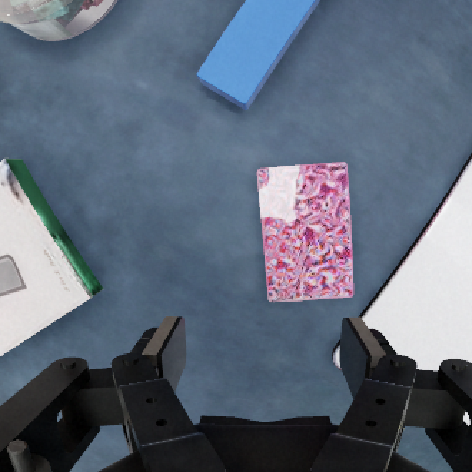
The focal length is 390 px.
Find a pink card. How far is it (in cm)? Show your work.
Position in the image: (322, 266)
Edge pixels: (301, 164), (312, 298)
Size in pixels = sqrt((312 - 301)^2 + (298 - 164)^2) = 134 px
Actual size: about 8.6 cm
Distance = focal length * actual size / size in pixels = 390 * 8.6 / 134 = 25.0 cm
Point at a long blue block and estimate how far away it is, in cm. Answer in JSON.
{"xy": [229, 75], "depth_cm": 20.3}
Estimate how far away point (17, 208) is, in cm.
22.1
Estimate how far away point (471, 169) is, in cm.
22.3
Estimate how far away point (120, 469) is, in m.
0.064
